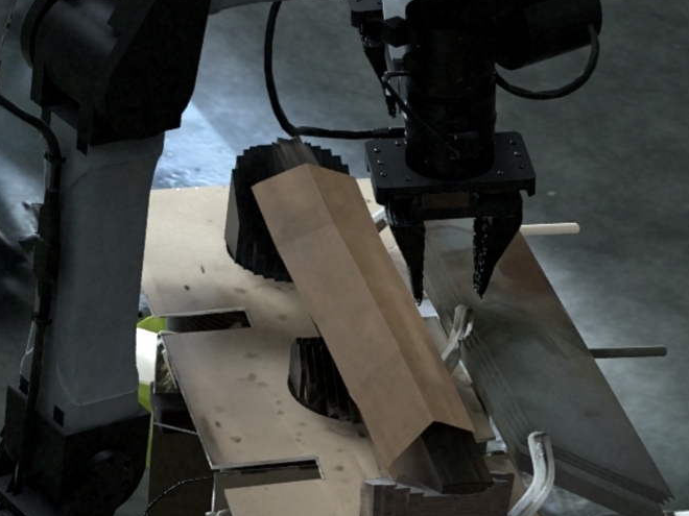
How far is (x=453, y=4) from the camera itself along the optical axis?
2.140 m

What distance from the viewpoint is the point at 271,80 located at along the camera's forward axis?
2.186 m

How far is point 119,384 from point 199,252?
1.698 feet

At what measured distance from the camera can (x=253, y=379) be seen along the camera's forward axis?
246.6 cm

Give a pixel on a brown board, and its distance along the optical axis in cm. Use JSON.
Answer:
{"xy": [313, 200], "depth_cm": 252.0}

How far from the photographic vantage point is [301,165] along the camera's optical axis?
255.7 centimetres

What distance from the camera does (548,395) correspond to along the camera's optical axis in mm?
2398

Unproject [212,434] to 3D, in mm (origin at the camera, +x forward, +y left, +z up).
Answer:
(2402, 90, -121)

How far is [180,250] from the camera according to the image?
2616 millimetres

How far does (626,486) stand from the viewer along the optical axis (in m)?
2.316

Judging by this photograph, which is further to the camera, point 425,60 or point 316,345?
point 316,345

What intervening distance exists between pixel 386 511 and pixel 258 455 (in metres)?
0.155

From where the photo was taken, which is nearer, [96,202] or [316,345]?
[96,202]

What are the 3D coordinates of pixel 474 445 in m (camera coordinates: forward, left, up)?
(2.284, -0.085, -0.122)

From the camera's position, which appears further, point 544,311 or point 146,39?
point 544,311

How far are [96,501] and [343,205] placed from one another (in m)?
0.471

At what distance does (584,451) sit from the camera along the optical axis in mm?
2340

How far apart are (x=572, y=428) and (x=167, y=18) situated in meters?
0.527
